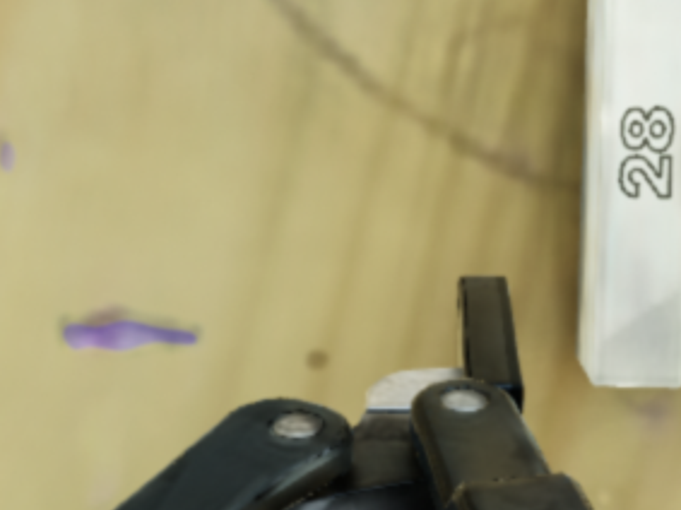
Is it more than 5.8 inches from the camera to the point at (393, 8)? yes
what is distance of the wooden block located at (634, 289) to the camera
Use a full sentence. The photo places the wooden block located at (634, 289) at a depth of 7.0 inches.
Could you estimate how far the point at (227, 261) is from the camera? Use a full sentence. From the look of it, the point at (227, 261) is 8.2 inches from the camera.
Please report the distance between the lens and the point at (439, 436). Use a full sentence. From the viewpoint of this photo, the point at (439, 436) is 4.5 inches away.
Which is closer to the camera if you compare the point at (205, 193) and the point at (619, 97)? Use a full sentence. When the point at (205, 193) and the point at (619, 97) are compared by distance to the camera, the closer is the point at (619, 97).
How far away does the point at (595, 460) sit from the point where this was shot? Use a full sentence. Relative to the camera, the point at (595, 460) sits at a depth of 8.1 inches.
